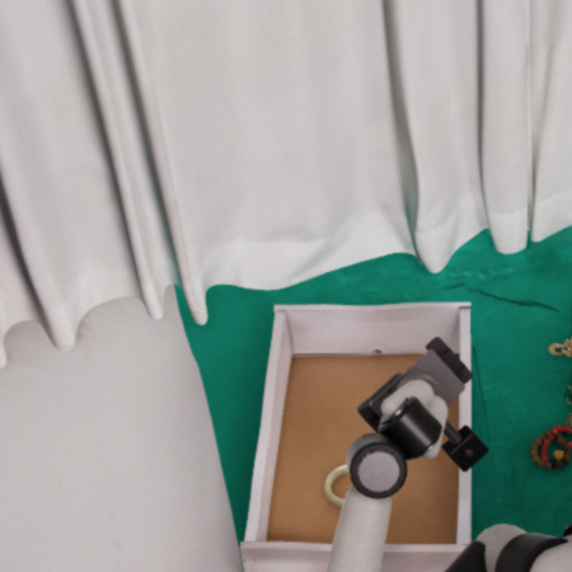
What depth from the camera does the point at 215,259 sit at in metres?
2.404

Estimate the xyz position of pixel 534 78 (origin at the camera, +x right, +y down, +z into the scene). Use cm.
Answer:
(41.7, -34.9, 221.2)

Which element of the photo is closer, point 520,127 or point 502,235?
point 520,127

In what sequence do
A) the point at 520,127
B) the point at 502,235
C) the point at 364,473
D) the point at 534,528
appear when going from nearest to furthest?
the point at 364,473 → the point at 534,528 → the point at 520,127 → the point at 502,235

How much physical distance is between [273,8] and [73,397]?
751 millimetres

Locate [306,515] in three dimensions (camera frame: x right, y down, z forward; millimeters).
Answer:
(32, 356, 2050)

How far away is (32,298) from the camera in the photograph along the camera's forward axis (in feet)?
7.817

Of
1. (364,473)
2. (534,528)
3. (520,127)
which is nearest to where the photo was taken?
(364,473)

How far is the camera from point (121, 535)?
2075mm

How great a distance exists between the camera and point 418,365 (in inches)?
62.48

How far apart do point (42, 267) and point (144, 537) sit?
50.3cm

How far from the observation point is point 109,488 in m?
2.145

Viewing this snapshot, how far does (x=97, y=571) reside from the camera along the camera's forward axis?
80.01 inches

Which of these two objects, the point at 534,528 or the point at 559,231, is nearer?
the point at 534,528

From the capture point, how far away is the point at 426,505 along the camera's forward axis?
2035mm

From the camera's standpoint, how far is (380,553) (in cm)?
146.4

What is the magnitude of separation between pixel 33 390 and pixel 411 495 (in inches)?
27.68

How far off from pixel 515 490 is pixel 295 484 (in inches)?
13.63

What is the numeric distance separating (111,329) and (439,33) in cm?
79.2

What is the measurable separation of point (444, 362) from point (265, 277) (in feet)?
2.781

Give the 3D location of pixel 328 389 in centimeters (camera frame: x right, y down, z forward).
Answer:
(7.2, 17.5, 223.1)

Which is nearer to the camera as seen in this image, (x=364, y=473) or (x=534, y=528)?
(x=364, y=473)

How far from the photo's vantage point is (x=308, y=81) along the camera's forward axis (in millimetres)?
2167
